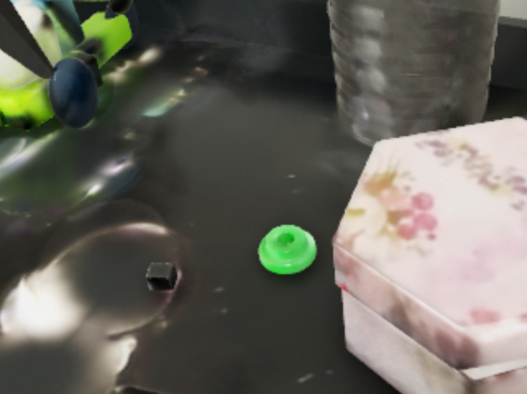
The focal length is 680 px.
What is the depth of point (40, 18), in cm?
47.0
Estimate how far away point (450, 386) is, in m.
0.285
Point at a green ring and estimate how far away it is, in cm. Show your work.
Pixel: (289, 256)
Edge pixels: (259, 249), (316, 249)
Apparent span = 316 - 259 = 57 px
Actual span ≈ 3.3 cm
Distance from the camera = focal length × actual span / apparent span = 680 × 3.3 / 57 = 39.4 cm
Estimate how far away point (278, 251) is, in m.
0.380
